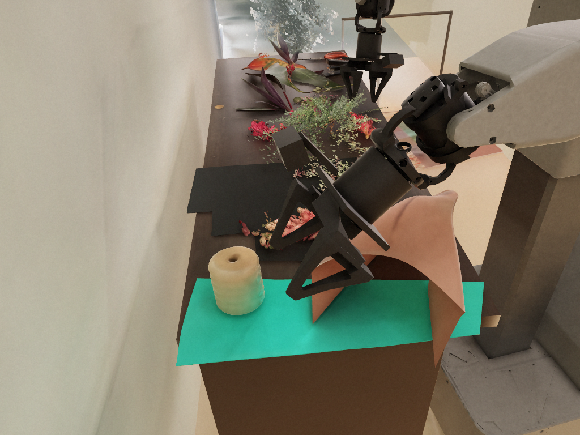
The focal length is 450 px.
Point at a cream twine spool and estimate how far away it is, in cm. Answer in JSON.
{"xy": [241, 286], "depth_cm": 64.0}
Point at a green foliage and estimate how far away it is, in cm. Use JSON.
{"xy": [332, 114], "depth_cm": 98.4}
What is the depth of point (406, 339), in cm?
62.9
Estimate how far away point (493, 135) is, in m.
0.399
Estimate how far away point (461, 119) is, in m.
0.388
